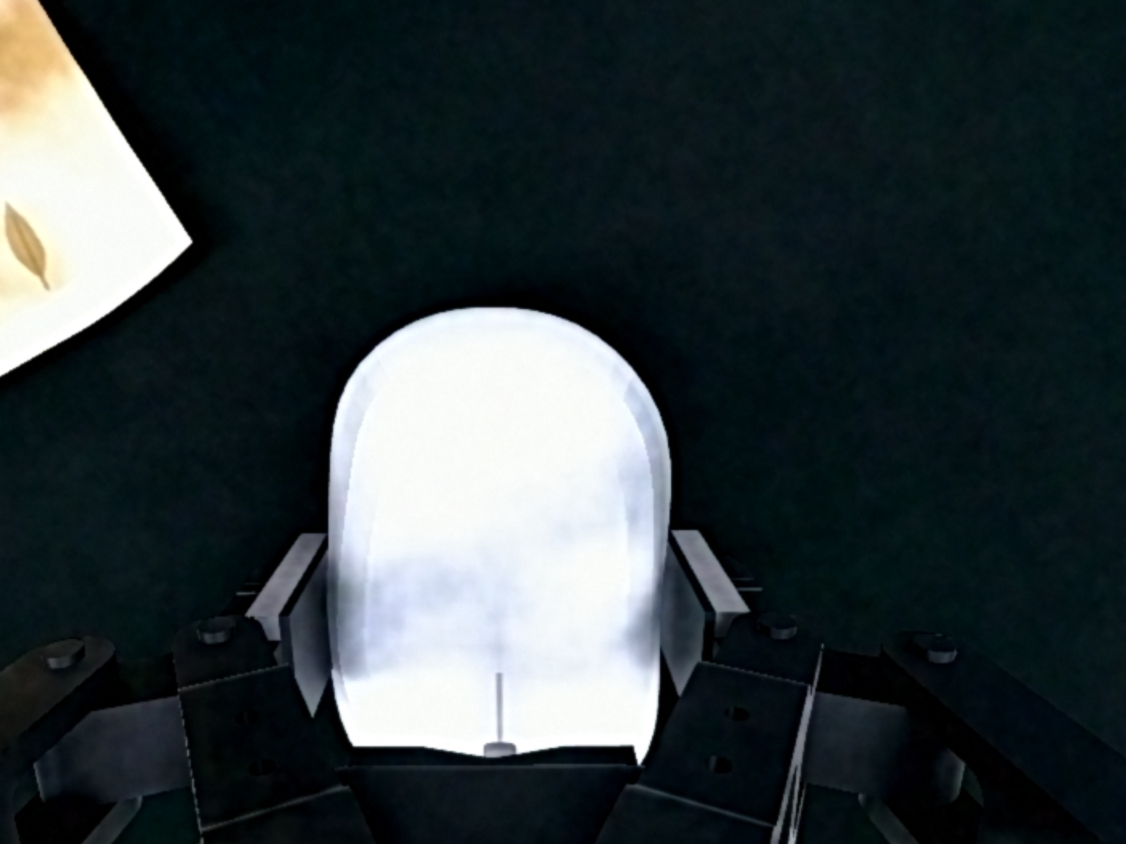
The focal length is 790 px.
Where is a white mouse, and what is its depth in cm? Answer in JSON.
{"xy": [526, 559], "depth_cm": 12.4}
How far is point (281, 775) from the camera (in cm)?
7.3
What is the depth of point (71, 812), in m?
0.104
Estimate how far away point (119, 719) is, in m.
0.102
